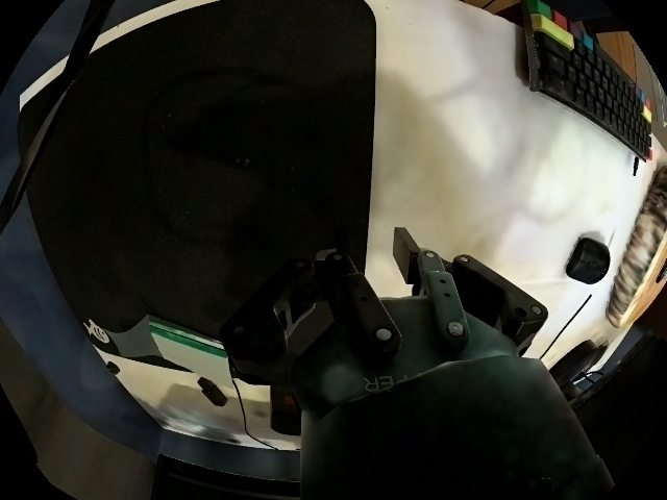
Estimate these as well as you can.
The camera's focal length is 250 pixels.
Vertical offset of the black computer mouse @ (586, 263) w.r.t. gripper axis, gripper frame. (in cm) Leave out the unit. Use signs: + is up. Answer: -4.0
Vertical offset of the surface at (132, 370) w.r.t. gripper axis, gripper frame. (in cm) Leave out the unit. Use signs: + is up. Answer: -25.2
Vertical offset of the surface at (526, 93) w.r.t. gripper axis, gripper frame. (in cm) Leave out the unit. Use signs: + is up. Answer: 12.9
Vertical offset of the surface at (577, 251) w.r.t. gripper axis, gripper frame. (in cm) Leave out the unit. Use signs: + is up. Answer: -3.0
Lateral offset direction of the black computer mouse @ (586, 263) relative to the TCP: left or right? Answer: right
